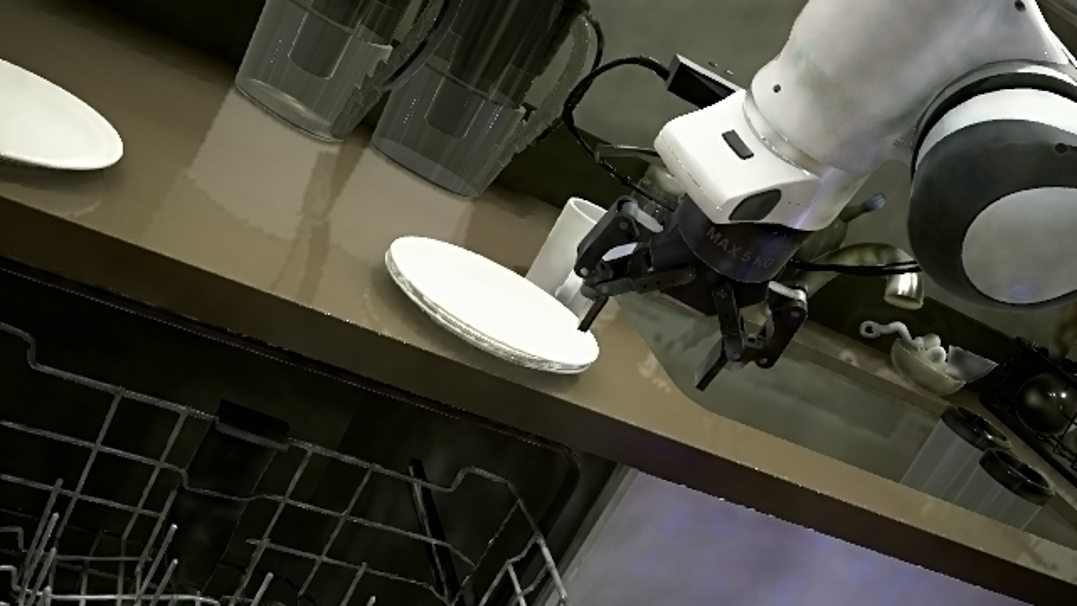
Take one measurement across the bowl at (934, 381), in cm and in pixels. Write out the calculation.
Physical size ≈ 7.8 cm
Edges: (911, 381), (933, 334)
Size in pixels = √((933 - 911)² + (381 - 334)²) = 52 px
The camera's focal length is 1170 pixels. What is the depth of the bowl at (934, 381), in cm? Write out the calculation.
Distance from the camera = focal length · physical size / size in pixels = 1170 · 7.8 / 52 = 175.5 cm
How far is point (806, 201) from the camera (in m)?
0.658
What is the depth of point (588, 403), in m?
0.983
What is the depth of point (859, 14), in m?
0.599
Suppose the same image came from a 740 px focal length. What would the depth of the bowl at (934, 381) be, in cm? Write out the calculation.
Distance from the camera = focal length · physical size / size in pixels = 740 · 7.8 / 52 = 111.0 cm
